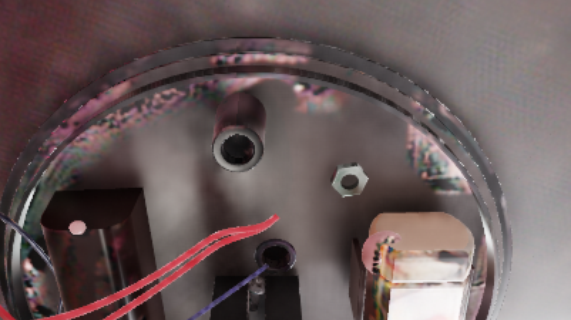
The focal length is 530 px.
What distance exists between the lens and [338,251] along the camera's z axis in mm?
121

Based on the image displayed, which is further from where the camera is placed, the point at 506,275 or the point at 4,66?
the point at 506,275

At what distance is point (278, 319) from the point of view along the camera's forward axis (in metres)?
0.111

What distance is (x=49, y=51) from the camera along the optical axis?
0.332ft

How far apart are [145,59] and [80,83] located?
0.015 metres

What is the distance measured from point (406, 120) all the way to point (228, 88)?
35mm

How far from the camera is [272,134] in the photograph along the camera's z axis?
0.107m

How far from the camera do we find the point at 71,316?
0.287 ft

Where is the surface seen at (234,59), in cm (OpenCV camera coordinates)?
(-1.0, -1.9, 10.0)

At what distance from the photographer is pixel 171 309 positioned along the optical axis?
12.7 cm

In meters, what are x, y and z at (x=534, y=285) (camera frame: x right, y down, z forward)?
(0.060, 0.030, 0.131)

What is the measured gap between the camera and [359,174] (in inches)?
4.34

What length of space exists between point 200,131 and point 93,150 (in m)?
0.022

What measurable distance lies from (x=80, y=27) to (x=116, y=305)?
55 millimetres

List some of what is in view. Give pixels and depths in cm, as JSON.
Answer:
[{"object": "nut", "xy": [336, 175], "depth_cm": 11.0}, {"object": "black clock back cover", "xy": [184, 118], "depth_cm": 10.5}]

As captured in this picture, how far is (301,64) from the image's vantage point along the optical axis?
101 mm

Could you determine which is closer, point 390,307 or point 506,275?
point 390,307
